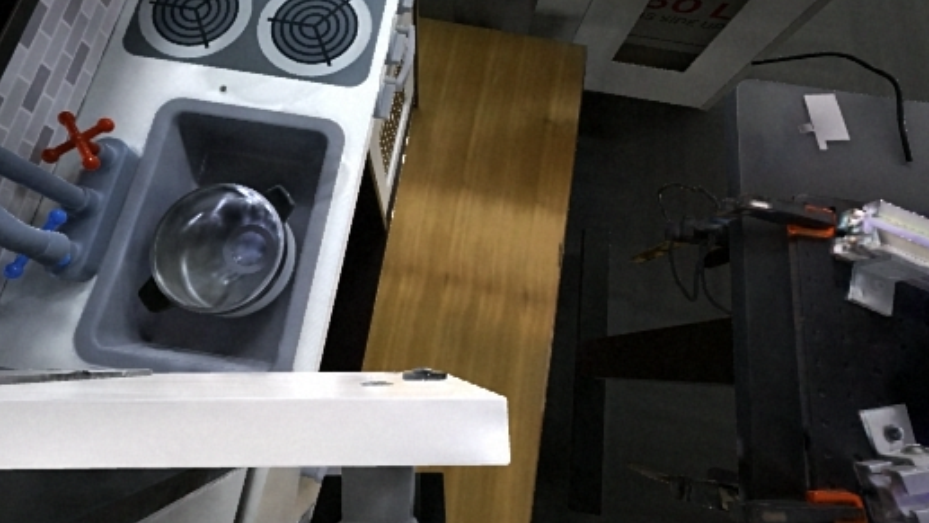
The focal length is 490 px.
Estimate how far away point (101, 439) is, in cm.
6.6
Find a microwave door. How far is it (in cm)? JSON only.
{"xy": [406, 432], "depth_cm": 6.7}
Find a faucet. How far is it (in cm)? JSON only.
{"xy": [38, 247], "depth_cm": 30.9}
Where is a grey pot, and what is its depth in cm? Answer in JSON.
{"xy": [180, 252], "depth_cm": 49.6}
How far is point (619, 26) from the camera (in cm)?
118.3
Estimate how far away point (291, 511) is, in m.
0.426
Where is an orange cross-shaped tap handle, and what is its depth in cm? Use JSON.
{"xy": [103, 126], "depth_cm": 40.4}
